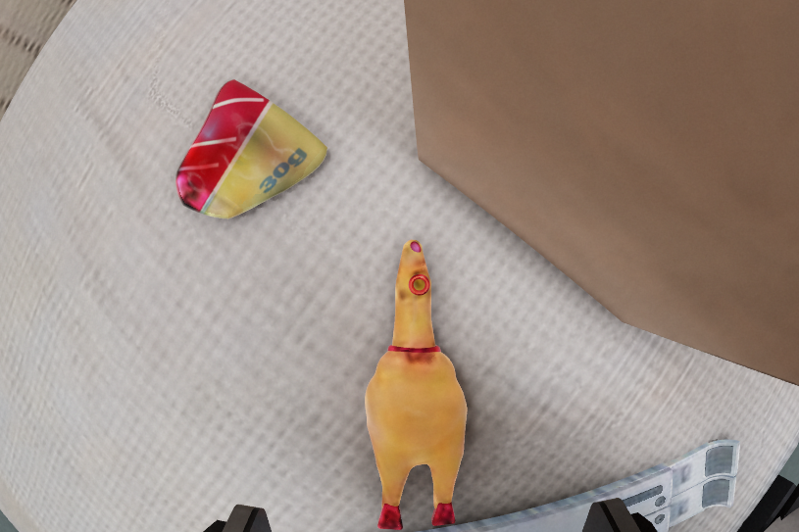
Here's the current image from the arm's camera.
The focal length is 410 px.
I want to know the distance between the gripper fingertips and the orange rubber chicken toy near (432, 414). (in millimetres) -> 80 mm.
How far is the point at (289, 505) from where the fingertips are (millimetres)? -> 168 mm.
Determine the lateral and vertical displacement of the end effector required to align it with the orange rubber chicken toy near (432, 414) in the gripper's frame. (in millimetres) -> Right: 5 mm, down: 16 mm.
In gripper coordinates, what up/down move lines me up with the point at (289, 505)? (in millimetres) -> Down: 107 mm.
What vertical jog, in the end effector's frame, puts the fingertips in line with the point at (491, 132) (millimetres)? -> Up: 101 mm.
